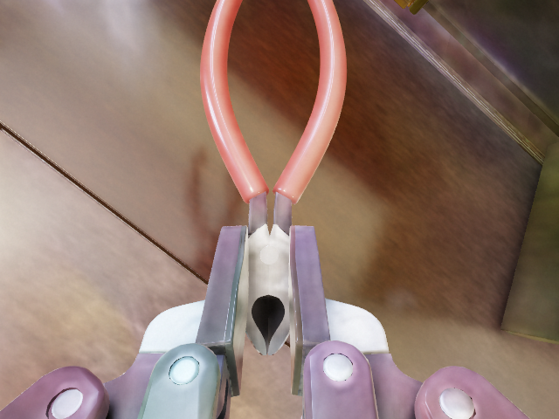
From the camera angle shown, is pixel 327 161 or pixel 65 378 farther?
pixel 327 161

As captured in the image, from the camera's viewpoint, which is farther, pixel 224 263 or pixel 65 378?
pixel 224 263

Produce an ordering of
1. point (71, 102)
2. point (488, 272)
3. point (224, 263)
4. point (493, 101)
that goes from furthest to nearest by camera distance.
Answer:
point (493, 101)
point (488, 272)
point (71, 102)
point (224, 263)

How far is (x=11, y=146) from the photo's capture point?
7.63 inches

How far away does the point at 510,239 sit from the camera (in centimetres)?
27.0

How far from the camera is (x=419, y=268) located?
247mm

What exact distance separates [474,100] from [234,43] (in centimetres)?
18.3

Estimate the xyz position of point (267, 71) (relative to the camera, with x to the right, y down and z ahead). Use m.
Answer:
(-0.008, -0.090, 0.239)

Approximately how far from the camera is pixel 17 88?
199 millimetres

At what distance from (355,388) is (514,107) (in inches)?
11.95

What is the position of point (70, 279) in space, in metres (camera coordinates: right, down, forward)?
(-0.110, 0.037, 0.193)

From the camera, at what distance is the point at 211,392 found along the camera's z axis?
2.38 inches

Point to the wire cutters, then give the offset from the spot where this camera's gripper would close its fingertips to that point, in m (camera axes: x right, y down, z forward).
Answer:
[306,158], offset (0.011, -0.028, 0.004)

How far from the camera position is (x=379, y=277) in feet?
0.782

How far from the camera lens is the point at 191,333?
0.075 m

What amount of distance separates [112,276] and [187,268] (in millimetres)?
39

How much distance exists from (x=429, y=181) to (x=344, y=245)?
8.1 cm

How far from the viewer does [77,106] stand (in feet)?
0.673
